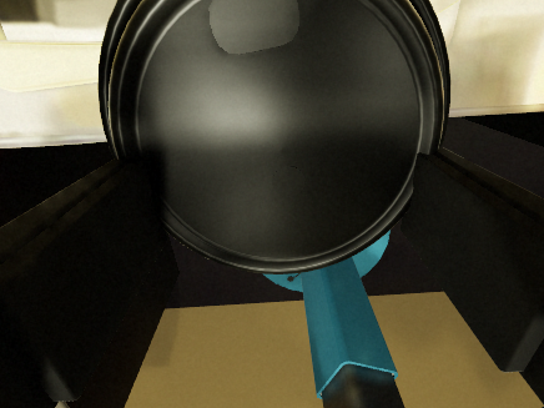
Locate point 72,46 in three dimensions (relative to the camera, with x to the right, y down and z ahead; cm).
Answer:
(-21.5, -17.2, 33.5)

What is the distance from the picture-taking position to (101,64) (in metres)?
0.068

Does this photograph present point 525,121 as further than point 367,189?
Yes

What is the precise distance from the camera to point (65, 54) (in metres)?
0.338

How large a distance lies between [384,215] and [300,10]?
50 millimetres

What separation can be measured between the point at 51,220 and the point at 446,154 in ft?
0.244

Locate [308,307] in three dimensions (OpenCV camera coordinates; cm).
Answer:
(11.1, 30.1, 82.7)

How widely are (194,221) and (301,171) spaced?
3.0cm

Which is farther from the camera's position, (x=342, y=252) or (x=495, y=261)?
(x=342, y=252)

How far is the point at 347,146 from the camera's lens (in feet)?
0.212

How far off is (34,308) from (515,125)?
0.797 meters

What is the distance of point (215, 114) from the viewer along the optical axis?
0.204 feet

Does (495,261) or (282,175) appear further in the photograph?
(282,175)

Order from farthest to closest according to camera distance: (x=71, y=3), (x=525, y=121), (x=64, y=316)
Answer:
(x=525, y=121) > (x=71, y=3) > (x=64, y=316)

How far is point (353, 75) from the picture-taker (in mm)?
58

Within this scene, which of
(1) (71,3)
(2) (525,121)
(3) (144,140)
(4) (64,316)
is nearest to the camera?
(4) (64,316)

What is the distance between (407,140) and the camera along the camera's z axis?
0.064m

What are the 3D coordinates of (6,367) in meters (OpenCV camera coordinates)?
(-0.031, 0.019, 0.036)

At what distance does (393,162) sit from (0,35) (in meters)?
0.432

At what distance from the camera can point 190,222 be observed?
0.246ft

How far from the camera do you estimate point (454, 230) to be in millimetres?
52

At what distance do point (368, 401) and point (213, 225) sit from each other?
61.6 centimetres

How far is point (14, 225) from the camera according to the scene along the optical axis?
43mm
